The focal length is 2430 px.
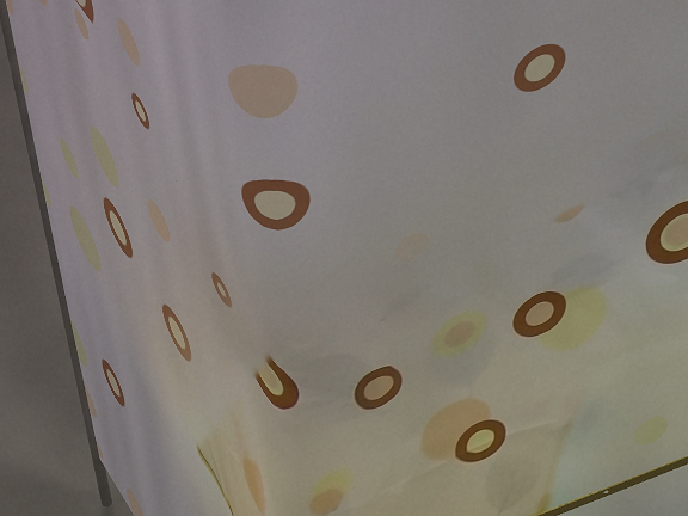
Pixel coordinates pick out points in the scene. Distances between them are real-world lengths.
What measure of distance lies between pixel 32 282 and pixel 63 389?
290 mm

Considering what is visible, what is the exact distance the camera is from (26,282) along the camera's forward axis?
4768mm

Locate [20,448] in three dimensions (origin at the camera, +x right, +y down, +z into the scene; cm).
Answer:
(-59.6, 35.1, 448.4)

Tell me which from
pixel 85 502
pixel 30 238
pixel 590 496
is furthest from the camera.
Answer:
pixel 30 238

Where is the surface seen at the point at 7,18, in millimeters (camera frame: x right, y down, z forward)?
(-488, -347, 3526)

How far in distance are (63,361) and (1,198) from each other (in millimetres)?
469

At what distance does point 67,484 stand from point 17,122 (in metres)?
0.975

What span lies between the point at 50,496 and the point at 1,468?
117mm

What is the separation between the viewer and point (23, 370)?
4613 millimetres

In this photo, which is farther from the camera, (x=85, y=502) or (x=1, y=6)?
(x=85, y=502)

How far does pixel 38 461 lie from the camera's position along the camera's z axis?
4.461 metres

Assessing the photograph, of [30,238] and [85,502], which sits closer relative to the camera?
[85,502]

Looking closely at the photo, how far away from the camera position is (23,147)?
502.9cm

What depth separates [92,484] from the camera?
14.495 feet

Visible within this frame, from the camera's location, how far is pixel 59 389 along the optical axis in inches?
180.15

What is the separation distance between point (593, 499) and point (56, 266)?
1001 millimetres

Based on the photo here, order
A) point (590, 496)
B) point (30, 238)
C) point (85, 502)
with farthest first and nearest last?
1. point (30, 238)
2. point (85, 502)
3. point (590, 496)

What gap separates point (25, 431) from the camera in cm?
451.1

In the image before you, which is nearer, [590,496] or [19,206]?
[590,496]

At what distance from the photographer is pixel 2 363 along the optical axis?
462.8 centimetres

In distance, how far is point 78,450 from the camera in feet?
14.675

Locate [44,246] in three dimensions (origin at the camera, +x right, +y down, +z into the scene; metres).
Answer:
(-0.595, -0.023, 4.832)

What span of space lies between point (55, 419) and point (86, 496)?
0.195m
